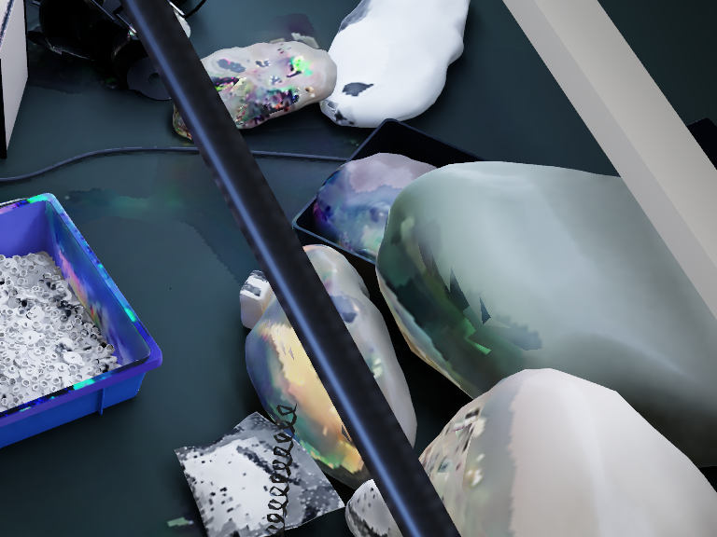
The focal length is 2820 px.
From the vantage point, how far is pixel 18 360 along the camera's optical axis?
2668 mm

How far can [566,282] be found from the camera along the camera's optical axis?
8.206 ft

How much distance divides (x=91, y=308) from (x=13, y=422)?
0.583 ft

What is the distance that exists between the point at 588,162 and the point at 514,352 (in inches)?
18.57

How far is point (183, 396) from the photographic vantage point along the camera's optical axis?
2.674 metres

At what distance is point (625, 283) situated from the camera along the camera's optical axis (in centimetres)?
250.8

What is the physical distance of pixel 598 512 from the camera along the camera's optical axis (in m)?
2.252

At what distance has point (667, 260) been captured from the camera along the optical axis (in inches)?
100.53

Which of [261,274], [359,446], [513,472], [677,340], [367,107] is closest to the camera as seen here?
[359,446]

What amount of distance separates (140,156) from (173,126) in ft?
0.184

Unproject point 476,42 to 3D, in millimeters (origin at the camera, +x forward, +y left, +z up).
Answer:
(3047, -128, 245)

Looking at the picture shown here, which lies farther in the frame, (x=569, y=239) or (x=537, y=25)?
(x=569, y=239)

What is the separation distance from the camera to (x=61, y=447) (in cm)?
262.3

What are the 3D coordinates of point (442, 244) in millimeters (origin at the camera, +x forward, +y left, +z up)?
(2524, -75, 21)

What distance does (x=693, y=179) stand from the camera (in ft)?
7.458

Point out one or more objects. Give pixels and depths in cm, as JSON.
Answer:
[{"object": "dark grey cable", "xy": [23, 178], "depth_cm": 286.6}]

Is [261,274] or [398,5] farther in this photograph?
[398,5]

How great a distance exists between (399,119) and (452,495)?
0.674 m
